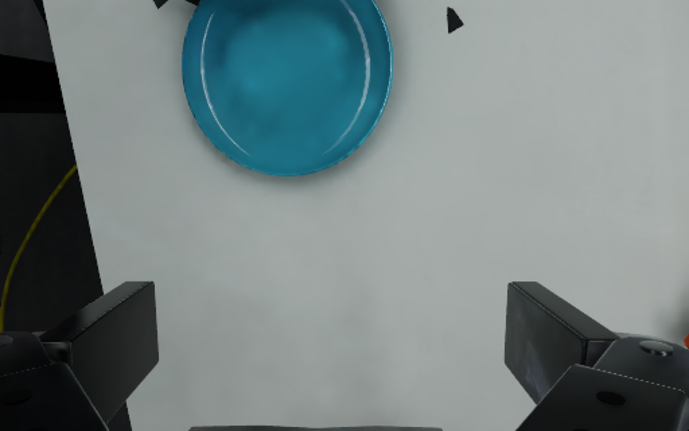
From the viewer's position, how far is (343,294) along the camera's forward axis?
249mm

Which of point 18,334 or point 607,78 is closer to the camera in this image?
point 18,334

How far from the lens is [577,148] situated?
0.219 m

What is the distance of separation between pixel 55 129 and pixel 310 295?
107.4 centimetres

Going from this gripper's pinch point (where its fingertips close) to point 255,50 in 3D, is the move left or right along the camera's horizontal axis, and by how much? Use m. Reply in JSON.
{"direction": "left", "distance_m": 0.039}

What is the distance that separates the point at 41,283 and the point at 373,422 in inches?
46.60

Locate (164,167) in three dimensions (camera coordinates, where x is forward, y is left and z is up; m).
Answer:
(0.249, 0.093, 0.025)

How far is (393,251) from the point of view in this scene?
0.240m

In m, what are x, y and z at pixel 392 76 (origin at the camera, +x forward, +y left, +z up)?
(0.213, -0.021, 0.062)

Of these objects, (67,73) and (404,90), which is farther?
(67,73)

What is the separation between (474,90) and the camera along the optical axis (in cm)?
22.0

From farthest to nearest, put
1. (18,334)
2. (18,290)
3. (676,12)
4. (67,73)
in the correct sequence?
(18,290), (67,73), (676,12), (18,334)

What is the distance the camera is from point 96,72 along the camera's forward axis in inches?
9.64

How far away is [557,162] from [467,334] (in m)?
0.094

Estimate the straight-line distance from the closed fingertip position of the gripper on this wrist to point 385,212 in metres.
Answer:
0.112

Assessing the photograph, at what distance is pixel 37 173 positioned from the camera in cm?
111.6

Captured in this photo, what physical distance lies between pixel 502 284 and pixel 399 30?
130 mm

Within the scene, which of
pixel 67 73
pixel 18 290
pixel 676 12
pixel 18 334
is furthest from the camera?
pixel 18 290

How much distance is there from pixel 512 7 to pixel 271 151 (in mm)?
127

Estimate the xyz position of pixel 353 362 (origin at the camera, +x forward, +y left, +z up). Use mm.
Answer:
(255, -5, -78)

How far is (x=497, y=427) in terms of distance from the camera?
0.251 meters

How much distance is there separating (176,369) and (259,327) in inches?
2.23

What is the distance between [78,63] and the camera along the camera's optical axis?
0.245 metres

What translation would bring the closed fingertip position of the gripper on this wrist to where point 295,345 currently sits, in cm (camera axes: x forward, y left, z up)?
(12.8, 2.3, -4.6)

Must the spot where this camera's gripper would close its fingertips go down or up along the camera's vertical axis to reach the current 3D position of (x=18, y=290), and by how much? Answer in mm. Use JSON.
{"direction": "down", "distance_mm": 160}

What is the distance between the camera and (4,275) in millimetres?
1183

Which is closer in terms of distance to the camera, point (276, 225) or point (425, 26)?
point (425, 26)
